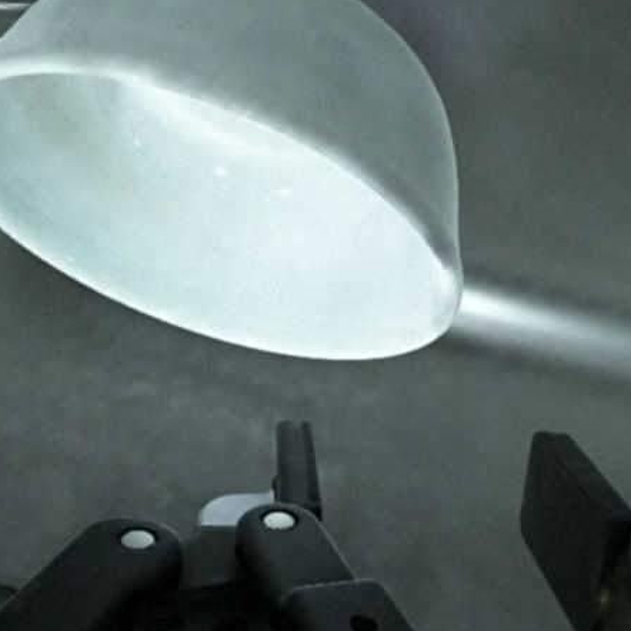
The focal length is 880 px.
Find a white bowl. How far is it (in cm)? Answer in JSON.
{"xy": [166, 124], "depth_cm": 23.8}
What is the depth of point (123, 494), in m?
0.27
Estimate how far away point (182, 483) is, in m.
0.27
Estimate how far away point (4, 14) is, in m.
0.23
